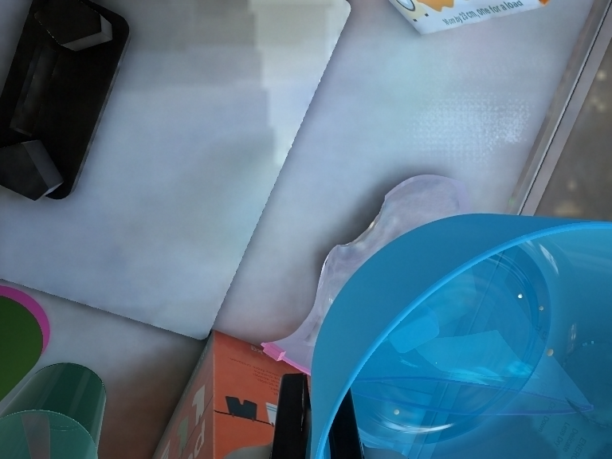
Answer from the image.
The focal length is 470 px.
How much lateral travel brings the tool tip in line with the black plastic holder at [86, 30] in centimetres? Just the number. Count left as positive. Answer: 13.6
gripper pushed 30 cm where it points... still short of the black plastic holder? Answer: No.
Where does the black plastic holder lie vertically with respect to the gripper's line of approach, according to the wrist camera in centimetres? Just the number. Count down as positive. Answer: -12.7
